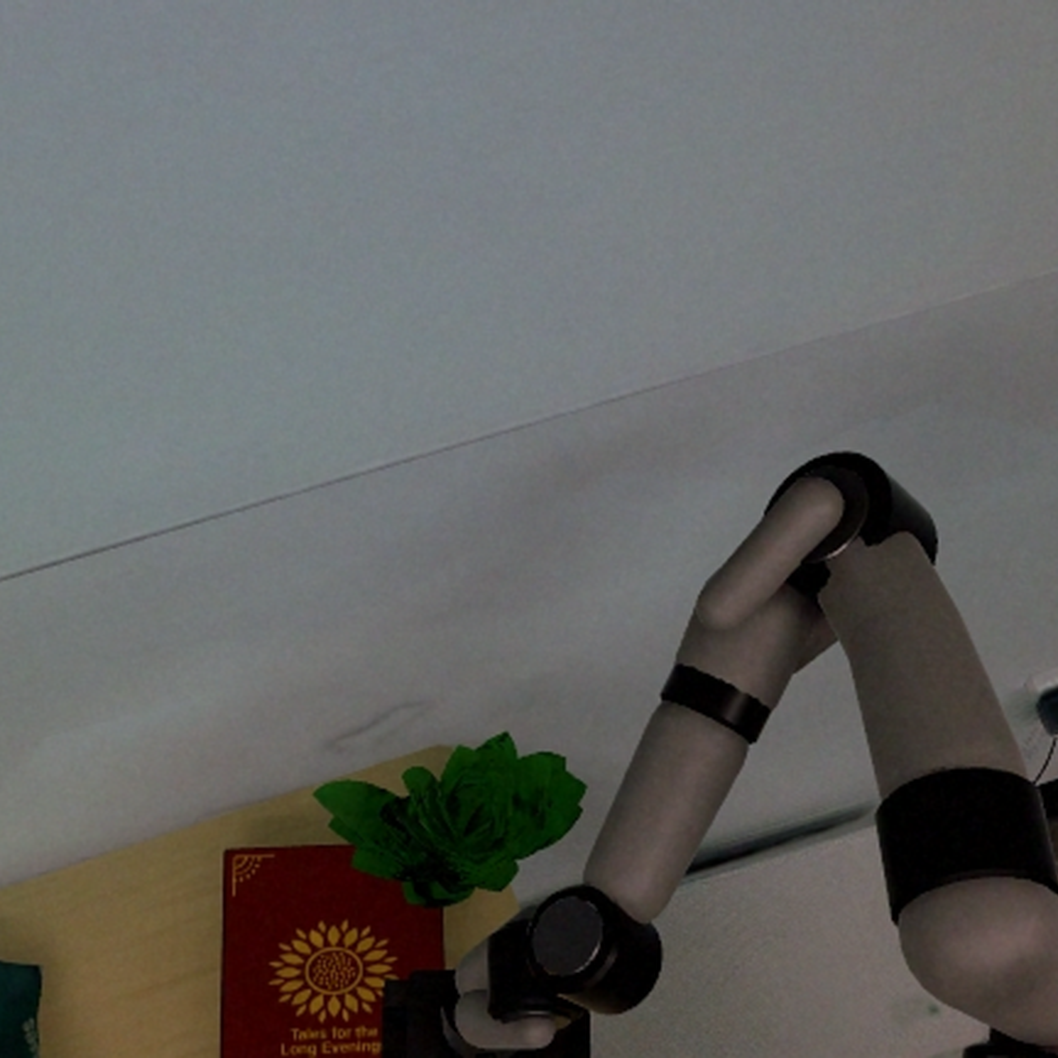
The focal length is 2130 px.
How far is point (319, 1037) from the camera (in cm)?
160.8
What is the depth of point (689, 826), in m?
1.234
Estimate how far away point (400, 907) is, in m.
1.656
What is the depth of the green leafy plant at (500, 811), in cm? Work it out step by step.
Physical span ≈ 18.7 cm
Edge pixels: (353, 854), (587, 787)
Span in the image = √((587 − 353)² + (854 − 787)²) = 243 px
Depth = focal length × physical span ÷ span in the image = 2130 × 18.7 ÷ 243 = 163.9 cm
